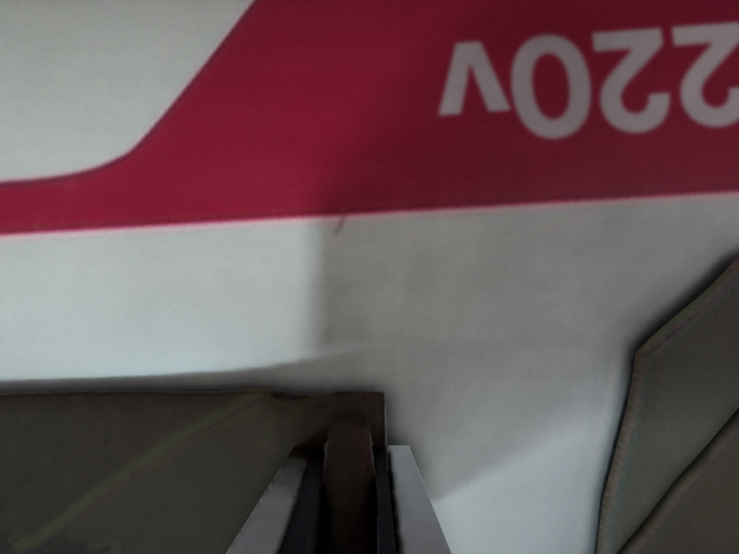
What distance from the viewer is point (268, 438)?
65 millimetres

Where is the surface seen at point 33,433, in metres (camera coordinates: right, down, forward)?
(-0.074, 0.034, 0.071)

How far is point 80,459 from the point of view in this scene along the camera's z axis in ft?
0.230

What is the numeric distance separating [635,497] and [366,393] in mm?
65

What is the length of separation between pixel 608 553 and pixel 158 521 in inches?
3.84

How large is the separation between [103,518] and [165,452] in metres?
0.021

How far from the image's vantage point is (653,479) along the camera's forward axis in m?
0.071

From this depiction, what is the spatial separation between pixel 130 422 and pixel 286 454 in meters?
0.036

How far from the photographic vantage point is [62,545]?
7.0 centimetres

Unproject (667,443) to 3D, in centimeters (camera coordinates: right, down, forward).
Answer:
(6.6, 3.7, 7.1)

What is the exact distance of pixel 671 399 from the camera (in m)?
0.072

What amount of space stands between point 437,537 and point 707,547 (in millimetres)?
74

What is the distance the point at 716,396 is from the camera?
7.2 centimetres

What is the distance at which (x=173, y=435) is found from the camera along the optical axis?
6.8cm

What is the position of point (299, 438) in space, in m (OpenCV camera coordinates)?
(-0.014, 0.032, 0.063)

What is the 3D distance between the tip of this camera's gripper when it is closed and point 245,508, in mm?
22

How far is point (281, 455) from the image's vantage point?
6.4 cm

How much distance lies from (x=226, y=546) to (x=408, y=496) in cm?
4.5

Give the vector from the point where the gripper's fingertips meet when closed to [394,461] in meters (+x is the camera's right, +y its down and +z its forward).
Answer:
(0.008, -0.012, -0.005)

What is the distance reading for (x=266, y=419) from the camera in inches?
2.57

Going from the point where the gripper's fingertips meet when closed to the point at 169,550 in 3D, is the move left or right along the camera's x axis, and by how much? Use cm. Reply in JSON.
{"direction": "left", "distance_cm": 3.8}
